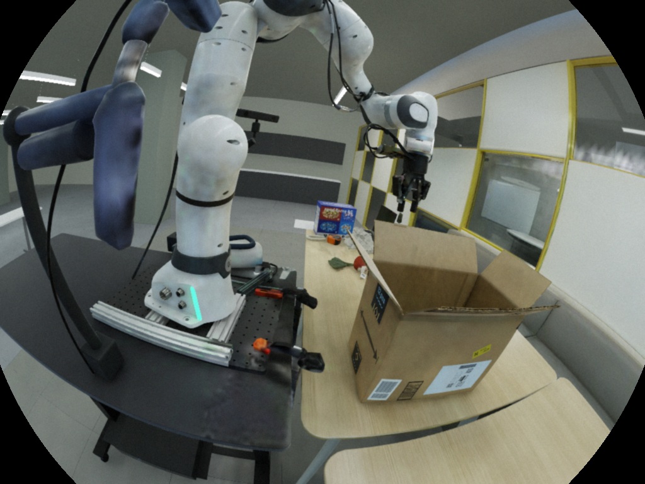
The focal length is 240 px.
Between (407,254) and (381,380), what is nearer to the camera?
(381,380)

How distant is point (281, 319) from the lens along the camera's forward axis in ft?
1.83

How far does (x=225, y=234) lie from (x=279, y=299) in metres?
0.26

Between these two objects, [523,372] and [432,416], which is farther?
[523,372]

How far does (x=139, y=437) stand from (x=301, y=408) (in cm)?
112.8

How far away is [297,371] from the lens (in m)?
0.43

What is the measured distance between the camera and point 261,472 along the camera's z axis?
0.78 m

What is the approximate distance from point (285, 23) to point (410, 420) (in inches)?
33.24

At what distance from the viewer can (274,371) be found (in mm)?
404

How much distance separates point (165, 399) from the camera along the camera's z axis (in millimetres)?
276

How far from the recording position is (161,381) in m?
0.31

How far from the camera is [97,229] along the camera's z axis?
106 millimetres

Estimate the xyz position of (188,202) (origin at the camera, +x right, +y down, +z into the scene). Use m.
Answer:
(-0.219, -0.064, 0.343)

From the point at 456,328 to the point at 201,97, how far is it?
61.1 centimetres

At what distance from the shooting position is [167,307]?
42.2 cm

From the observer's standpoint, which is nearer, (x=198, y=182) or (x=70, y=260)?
(x=198, y=182)

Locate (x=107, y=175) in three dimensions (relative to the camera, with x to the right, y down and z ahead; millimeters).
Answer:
(-126, -39, 95)

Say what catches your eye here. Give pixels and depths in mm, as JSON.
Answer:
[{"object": "brown cardboard box", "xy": [456, 319], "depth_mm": 359}, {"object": "plush radish", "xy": [332, 263], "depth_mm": 1096}]
